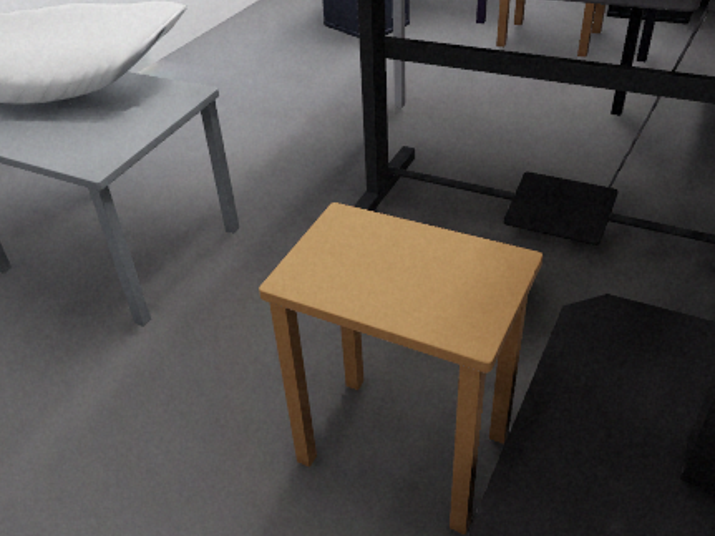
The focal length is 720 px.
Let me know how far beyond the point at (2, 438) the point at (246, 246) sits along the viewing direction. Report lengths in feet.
1.5

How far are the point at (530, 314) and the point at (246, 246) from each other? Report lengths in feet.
2.4

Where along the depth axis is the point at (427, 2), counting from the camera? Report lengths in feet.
10.2

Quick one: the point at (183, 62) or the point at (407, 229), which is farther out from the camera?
point at (183, 62)

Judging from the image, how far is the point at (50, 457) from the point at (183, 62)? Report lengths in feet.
6.1

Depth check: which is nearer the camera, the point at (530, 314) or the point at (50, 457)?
point at (50, 457)

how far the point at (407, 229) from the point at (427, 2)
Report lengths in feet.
7.2

